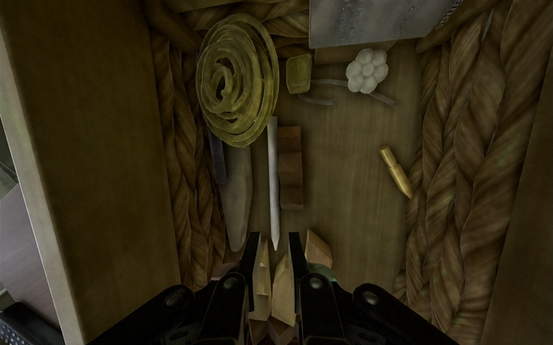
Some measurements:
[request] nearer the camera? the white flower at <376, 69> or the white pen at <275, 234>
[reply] The white flower
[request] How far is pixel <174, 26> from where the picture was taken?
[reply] 89 mm
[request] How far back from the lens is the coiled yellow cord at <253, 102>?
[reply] 94 mm
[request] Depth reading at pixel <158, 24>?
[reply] 85 mm
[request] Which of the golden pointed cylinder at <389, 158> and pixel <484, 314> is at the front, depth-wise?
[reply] Pixel <484, 314>
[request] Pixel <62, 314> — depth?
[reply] 61 mm
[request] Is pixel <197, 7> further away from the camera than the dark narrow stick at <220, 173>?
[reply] No
